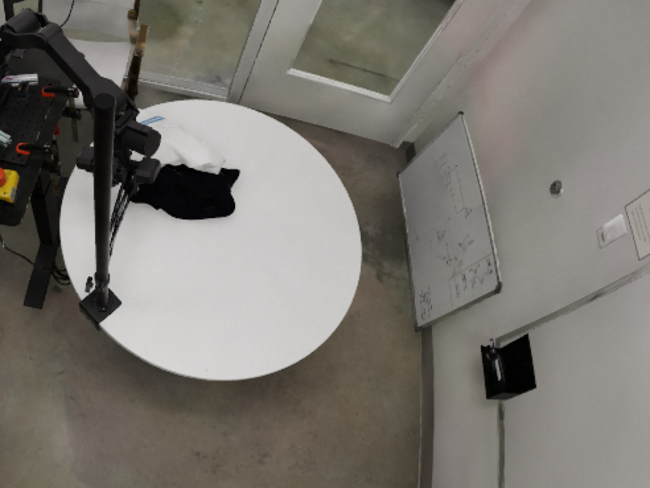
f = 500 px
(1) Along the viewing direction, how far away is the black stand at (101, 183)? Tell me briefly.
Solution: Somewhere near 65 cm.
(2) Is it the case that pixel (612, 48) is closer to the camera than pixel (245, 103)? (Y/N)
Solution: Y
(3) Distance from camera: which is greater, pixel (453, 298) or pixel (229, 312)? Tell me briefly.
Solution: I'd go with pixel (453, 298).
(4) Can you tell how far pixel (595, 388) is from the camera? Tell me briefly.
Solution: It's 137 cm away.
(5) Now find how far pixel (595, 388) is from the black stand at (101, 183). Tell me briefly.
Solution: Best guess: 148 cm.
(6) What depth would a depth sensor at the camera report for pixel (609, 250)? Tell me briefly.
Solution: Pixel (609, 250) sits about 144 cm away.
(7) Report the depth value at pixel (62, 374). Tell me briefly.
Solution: 163 cm, roughly.
